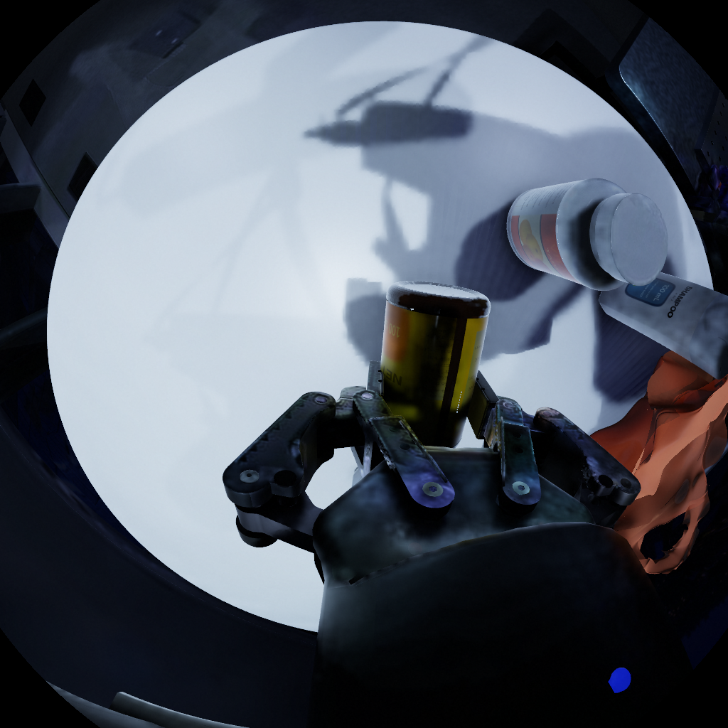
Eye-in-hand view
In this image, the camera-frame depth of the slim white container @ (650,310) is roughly thirteen centimetres.
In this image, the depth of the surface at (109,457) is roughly twenty-nine centimetres.
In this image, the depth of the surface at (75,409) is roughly twenty-seven centimetres.
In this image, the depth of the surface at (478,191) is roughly seventeen centimetres.
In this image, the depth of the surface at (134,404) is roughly twenty-five centimetres.
